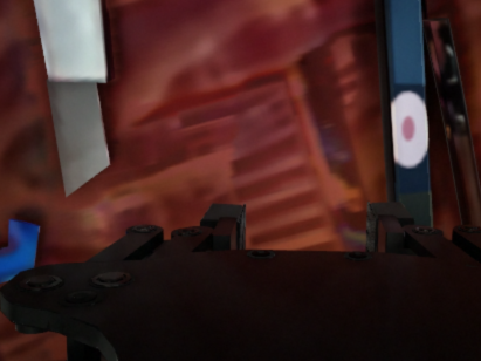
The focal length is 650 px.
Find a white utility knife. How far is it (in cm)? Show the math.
Pixel: (66, 39)
Endpoints: (42, 48), (111, 37)
Span in pixels = √((111 − 42)² + (48 − 37)²) = 70 px
True span ≈ 2.1 cm
Depth = focal length × true span ÷ span in pixels = 650 × 2.1 ÷ 70 = 19.5 cm
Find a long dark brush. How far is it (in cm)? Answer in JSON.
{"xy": [448, 76], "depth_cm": 19.9}
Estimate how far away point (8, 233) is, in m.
0.217
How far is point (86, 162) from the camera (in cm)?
21.0
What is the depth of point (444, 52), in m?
0.197
